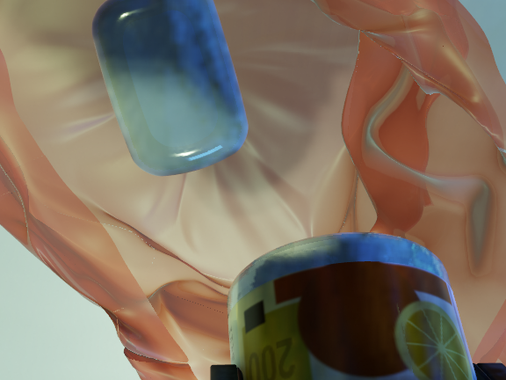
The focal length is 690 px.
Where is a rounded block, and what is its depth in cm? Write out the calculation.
Pixel: (173, 119)
Edges: (109, 97), (232, 62)
Size in pixels = sqrt((232 - 109)**2 + (97 - 62)**2) = 128 px
Actual size ~ 4.1 cm
Depth = focal length * actual size / size in pixels = 690 * 4.1 / 128 = 22.1 cm
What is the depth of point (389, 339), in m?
0.139
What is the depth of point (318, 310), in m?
0.145
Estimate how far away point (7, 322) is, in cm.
33.1
